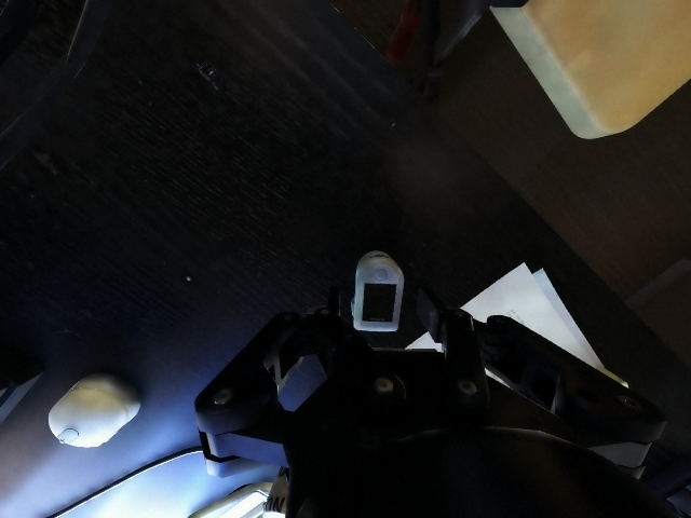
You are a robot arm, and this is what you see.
distance from camera to the white computer mouse @ (81, 406) - 206mm
the surface at (528, 413) z distance from camera - 65mm
depth of the surface at (498, 206) - 182mm
3D dist the surface at (342, 258) to the white computer mouse @ (81, 406) - 281mm
the surface at (34, 504) to the surface at (425, 324) straight line - 562mm
viewer distance to the surface at (342, 258) - 196mm
the surface at (256, 407) depth value - 66mm
far object the surface at (34, 504) vs the surface at (425, 324) - the surface at (34, 504)
